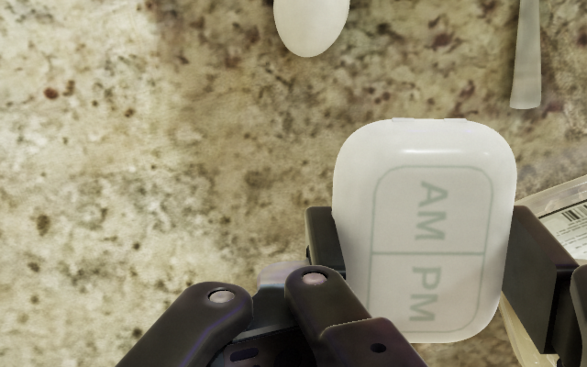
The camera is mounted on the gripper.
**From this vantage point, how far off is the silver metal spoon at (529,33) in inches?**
12.1

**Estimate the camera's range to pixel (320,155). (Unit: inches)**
13.1

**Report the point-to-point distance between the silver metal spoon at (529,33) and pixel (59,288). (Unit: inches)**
11.3

